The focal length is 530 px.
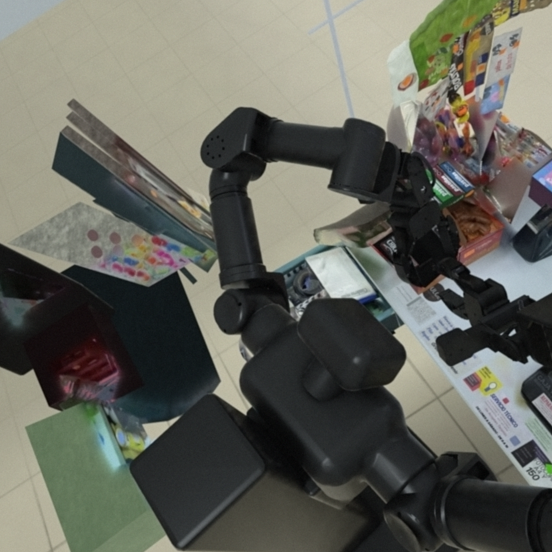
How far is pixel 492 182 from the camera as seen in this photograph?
1.25 meters

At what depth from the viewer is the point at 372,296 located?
129.4 cm

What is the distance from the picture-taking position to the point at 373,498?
1.83m

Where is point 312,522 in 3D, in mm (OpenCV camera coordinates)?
(73, 497, 1071)

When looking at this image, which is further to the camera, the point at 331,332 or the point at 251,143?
the point at 251,143

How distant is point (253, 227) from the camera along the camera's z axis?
1019mm

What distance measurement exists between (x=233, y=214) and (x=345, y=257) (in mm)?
442

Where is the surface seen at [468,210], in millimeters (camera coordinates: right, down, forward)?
(445, -150, 1228)

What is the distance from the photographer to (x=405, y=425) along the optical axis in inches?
32.19

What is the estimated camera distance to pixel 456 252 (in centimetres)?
106.3

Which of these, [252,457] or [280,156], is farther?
[280,156]

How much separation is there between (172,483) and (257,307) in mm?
345

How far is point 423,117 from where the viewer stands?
3.913ft

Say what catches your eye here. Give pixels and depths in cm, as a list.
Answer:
- white notebook (337, 276): 133.4 cm
- dark tape dispenser (538, 239): 114.2 cm

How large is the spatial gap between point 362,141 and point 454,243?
1.101 ft

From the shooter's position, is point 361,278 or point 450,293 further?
point 361,278

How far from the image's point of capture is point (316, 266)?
1.36m

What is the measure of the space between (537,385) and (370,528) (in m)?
0.91
